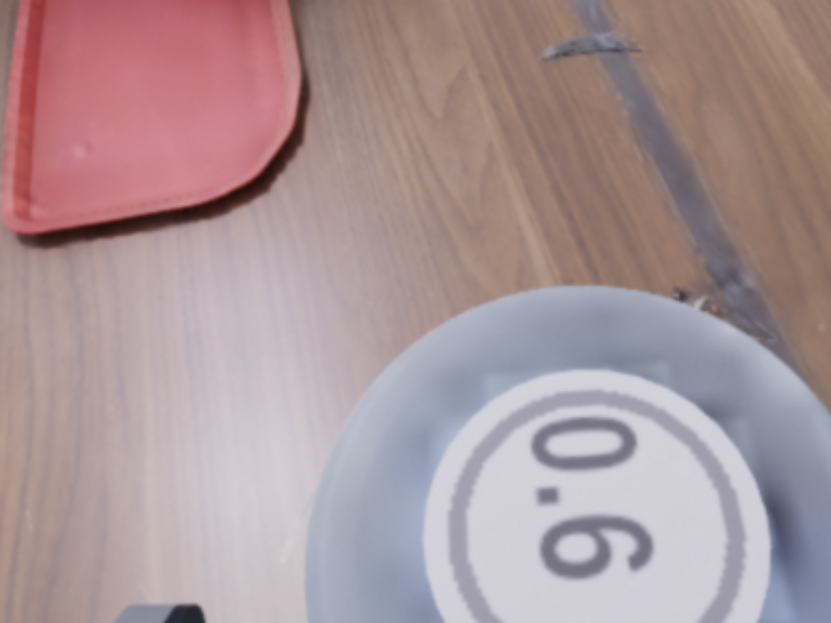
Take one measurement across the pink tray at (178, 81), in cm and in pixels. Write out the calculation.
Actual size ≈ 15.0 cm
Edges: (10, 74), (296, 43)
Apparent size = √((296 - 10)² + (74 - 43)²) = 288 px
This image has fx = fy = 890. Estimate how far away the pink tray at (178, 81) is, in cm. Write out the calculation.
Depth = focal length × actual size / apparent size = 890 × 15.0 / 288 = 46.4 cm
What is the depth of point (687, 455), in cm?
10.9
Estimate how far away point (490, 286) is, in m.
0.403
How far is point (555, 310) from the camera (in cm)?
12.1
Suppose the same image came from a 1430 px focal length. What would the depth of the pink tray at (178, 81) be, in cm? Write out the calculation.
Depth = focal length × actual size / apparent size = 1430 × 15.0 / 288 = 74.5 cm
